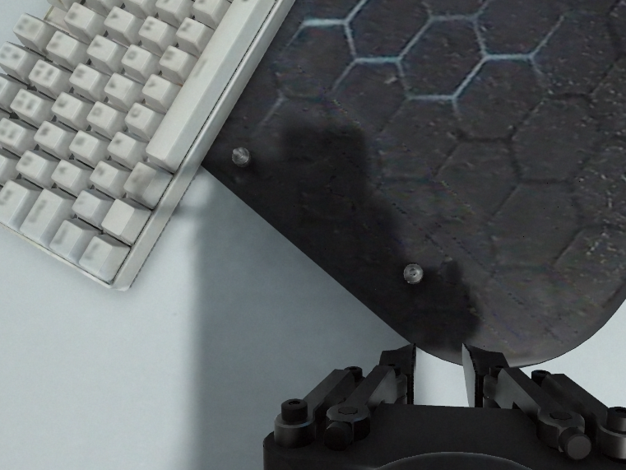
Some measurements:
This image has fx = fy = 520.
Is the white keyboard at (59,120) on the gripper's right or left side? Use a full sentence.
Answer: Relative to my fingers, the white keyboard at (59,120) is on my left.
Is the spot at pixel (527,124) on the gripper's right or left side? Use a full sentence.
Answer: Relative to my fingers, the spot at pixel (527,124) is on my right.
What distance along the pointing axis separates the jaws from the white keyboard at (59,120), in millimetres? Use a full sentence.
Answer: Ignoring sideways offset, the white keyboard at (59,120) is ahead of the fingertips along the gripper's axis by 62mm.
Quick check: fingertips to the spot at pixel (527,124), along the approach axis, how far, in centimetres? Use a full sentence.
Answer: The fingertips would come level with the spot at pixel (527,124) after a forward move of 8.2cm.
